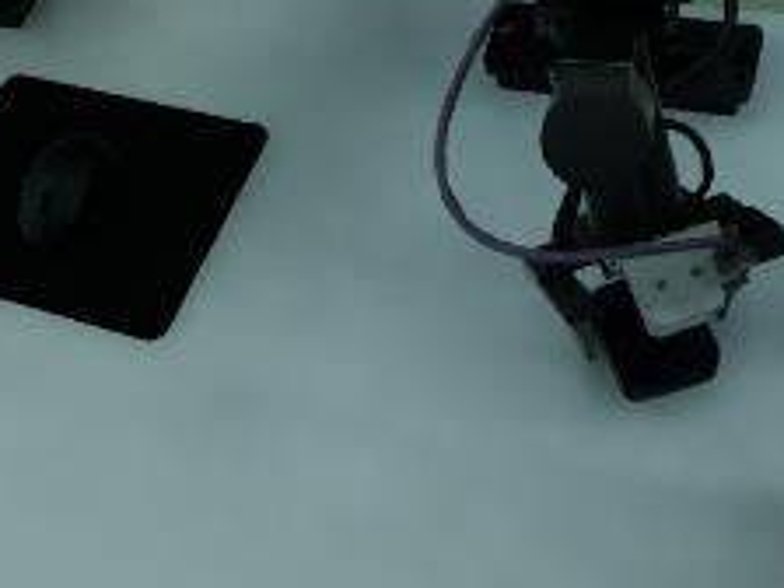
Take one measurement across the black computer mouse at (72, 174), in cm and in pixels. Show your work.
True size ≈ 9.8 cm
Edges: (30, 241), (97, 136)
Size in the image = √((97 - 30)² + (241 - 136)²) = 125 px
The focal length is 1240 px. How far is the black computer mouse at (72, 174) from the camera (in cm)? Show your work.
Depth = focal length × true size / size in the image = 1240 × 9.8 / 125 = 97.2 cm
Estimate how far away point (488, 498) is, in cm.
79.4
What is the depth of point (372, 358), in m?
0.864
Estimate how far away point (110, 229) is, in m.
0.966
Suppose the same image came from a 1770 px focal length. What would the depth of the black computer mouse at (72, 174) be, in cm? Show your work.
Depth = focal length × true size / size in the image = 1770 × 9.8 / 125 = 138.8 cm
